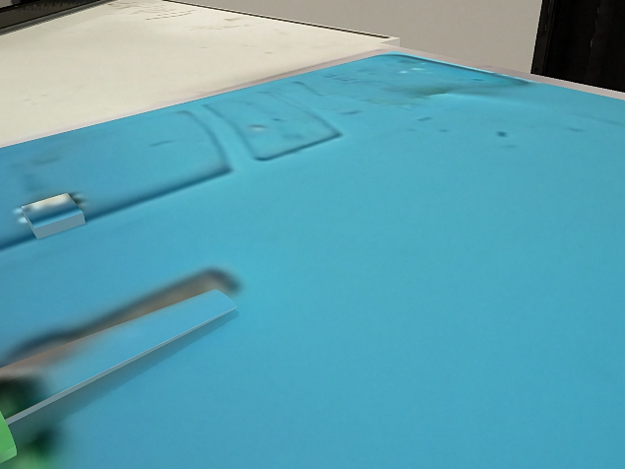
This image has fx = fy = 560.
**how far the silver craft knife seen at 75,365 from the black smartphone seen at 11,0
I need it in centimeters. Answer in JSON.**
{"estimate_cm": 23.9}

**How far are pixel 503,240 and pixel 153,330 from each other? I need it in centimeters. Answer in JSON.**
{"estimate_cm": 5.2}

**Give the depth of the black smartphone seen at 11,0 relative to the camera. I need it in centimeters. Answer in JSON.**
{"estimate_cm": 24.0}

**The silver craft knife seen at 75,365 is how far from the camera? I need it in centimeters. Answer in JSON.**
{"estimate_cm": 5.9}

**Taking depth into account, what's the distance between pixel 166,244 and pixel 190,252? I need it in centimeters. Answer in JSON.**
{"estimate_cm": 0.5}

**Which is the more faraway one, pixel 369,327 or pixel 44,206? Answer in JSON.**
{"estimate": "pixel 44,206"}

